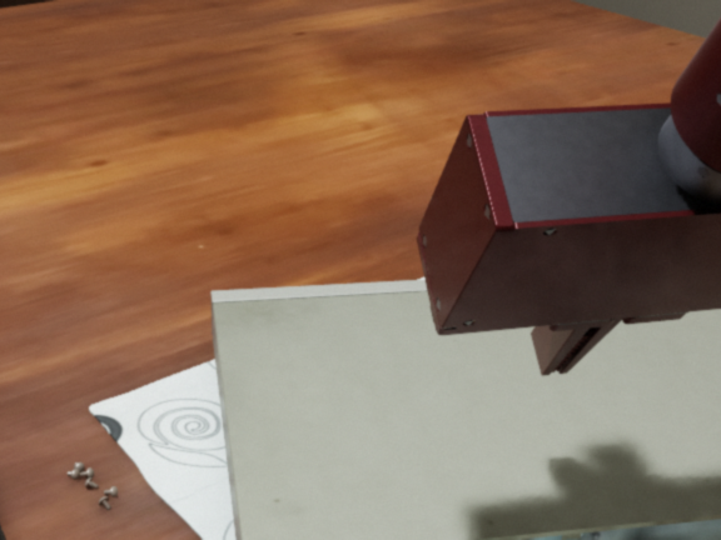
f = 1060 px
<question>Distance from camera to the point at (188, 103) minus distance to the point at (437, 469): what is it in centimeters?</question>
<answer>61.9</answer>
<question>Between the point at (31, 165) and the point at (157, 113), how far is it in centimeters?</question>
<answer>18.2</answer>
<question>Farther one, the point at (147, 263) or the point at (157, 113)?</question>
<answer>point at (157, 113)</answer>
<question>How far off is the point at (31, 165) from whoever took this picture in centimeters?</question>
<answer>100.6</answer>
